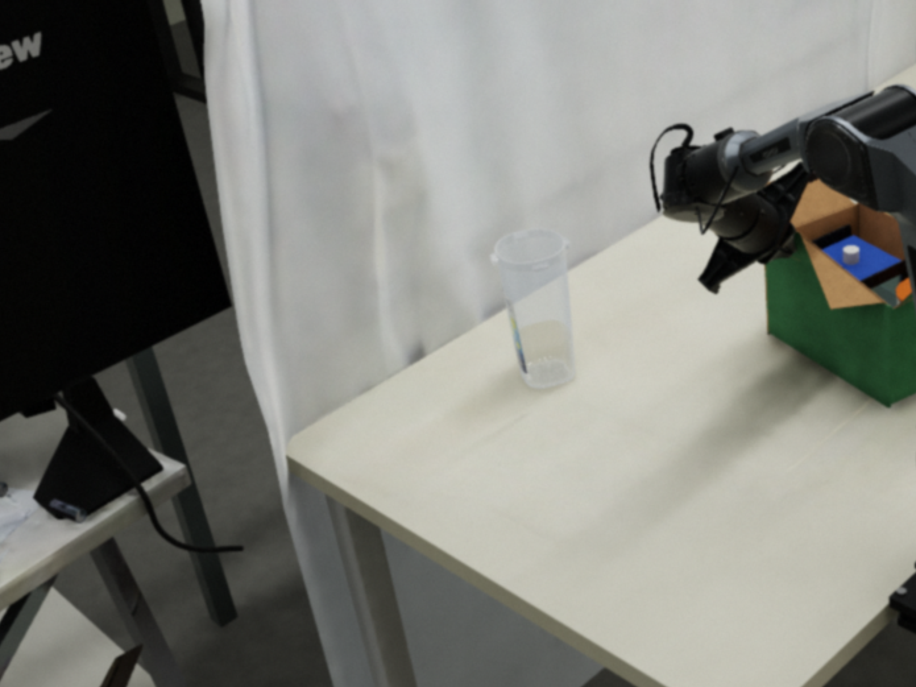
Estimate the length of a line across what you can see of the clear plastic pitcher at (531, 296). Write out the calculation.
Real size ≈ 18.2 cm
Opposite edges: (529, 229), (536, 387)
Apparent size = √((536 − 529)² + (387 − 229)²) = 158 px
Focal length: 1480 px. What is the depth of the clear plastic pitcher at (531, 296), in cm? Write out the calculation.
Distance = focal length × real size / apparent size = 1480 × 18.2 / 158 = 170.5 cm
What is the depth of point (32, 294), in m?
1.56
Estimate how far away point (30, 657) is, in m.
2.53
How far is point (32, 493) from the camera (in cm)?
165.3
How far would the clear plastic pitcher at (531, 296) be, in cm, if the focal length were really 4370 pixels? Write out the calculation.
Distance = focal length × real size / apparent size = 4370 × 18.2 / 158 = 503.4 cm
